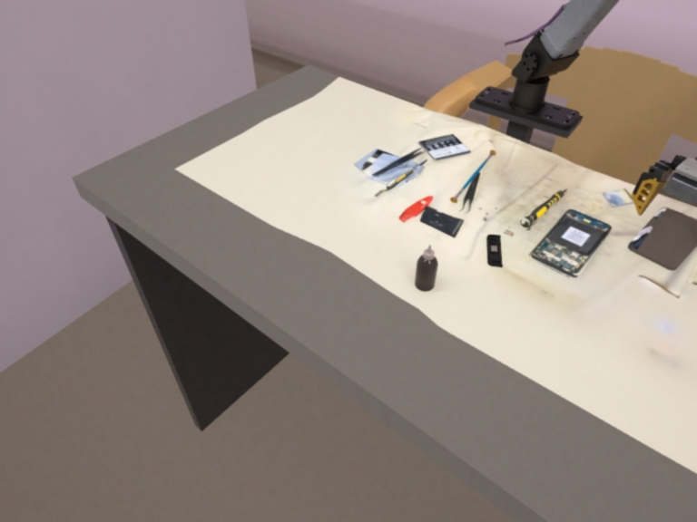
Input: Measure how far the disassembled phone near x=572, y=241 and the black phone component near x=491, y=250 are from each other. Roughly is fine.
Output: Around 5 inches
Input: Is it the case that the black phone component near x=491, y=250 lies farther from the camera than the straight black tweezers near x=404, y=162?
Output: No
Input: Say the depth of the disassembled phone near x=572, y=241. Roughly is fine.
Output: Around 30 inches
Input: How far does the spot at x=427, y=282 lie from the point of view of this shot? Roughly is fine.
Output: Around 27 inches
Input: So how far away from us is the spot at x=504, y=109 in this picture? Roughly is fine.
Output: Around 41 inches
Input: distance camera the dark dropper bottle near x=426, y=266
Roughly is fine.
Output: Around 26 inches
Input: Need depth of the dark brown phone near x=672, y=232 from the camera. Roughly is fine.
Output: Around 31 inches
